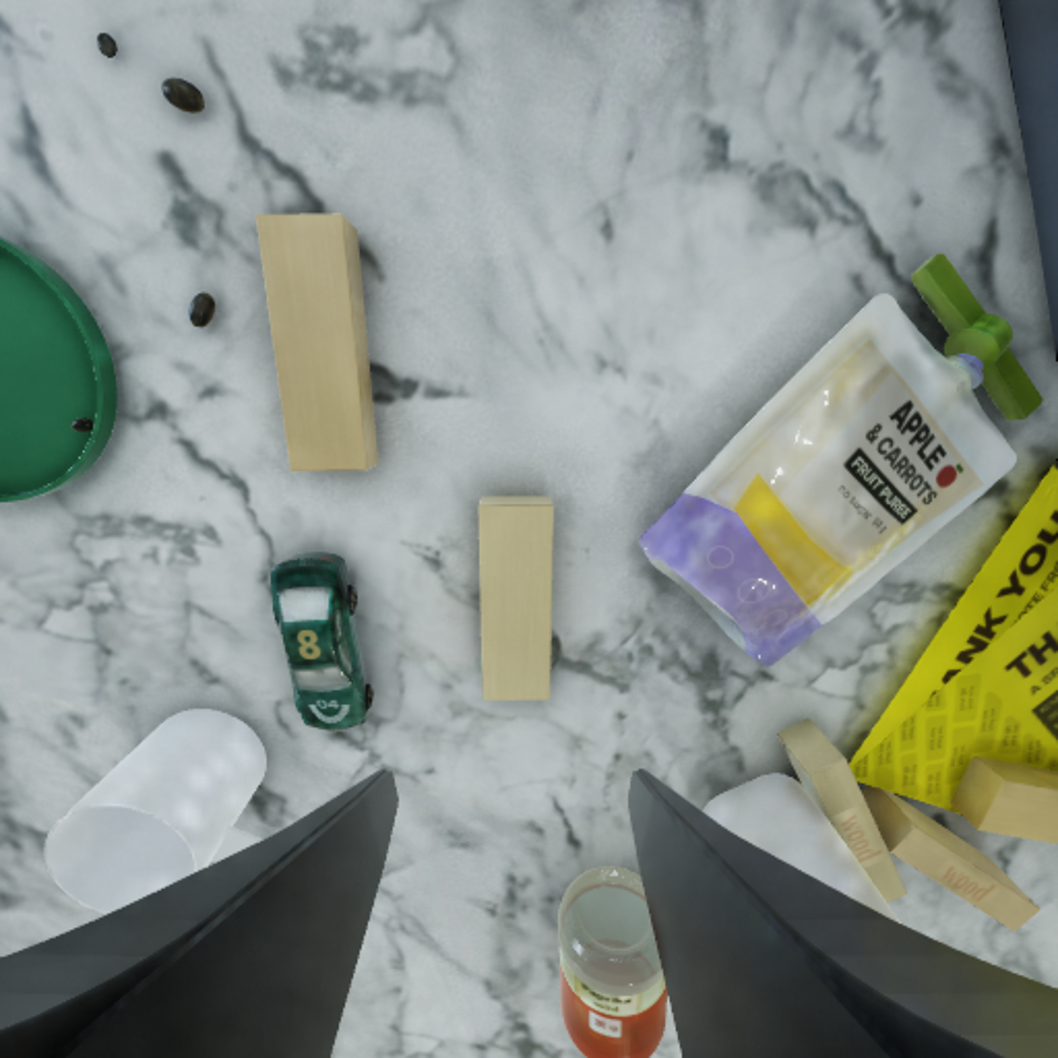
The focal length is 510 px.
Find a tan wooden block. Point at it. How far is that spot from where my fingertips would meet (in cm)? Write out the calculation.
Where the fingertips would meet: at (513, 783), depth ≈ 11.2 cm
Tan wooden block: at (327, 329), depth ≈ 15.5 cm
Forward = object depth − fingertip depth = 15.5 − 11.2 = 4.3 cm
Right of the fingertips ≈ -5.8 cm
Down from the fingertips ≈ -11.6 cm
Straight-line distance = √(forward² + right² + down²) = √(4.3² + (-5.8)² + (-11.6)²) = 13.7 cm
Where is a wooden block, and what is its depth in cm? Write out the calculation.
Pixel: (503, 616)
Opposite edges: (516, 496), (516, 700)
Apparent size = 700 − 496 = 204 px
Actual size ≈ 7.6 cm
Depth = focal length × actual size ÷ apparent size = 510 × 7.6 ÷ 204 = 19.0 cm
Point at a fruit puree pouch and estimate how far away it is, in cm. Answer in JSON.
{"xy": [854, 412], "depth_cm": 15.8}
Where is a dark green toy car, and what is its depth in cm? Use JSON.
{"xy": [331, 705], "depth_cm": 19.2}
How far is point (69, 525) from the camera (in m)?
0.184
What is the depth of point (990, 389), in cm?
17.2
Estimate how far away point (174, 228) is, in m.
0.161
